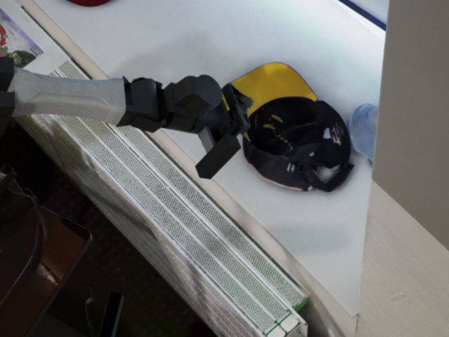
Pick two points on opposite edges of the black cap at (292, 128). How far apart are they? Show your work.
Real span: about 25.9 cm
Opposite edges: (279, 62), (306, 191)
Span in pixels = sqrt((306 - 279)^2 + (191 - 62)^2) = 132 px
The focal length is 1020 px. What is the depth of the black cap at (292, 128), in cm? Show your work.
Depth = focal length * real span / span in pixels = 1020 * 25.9 / 132 = 200.1 cm
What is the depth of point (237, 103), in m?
1.786
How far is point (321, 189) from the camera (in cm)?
185.4
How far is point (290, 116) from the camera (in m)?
1.934
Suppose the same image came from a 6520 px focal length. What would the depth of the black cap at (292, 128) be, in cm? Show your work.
Depth = focal length * real span / span in pixels = 6520 * 25.9 / 132 = 1279.3 cm
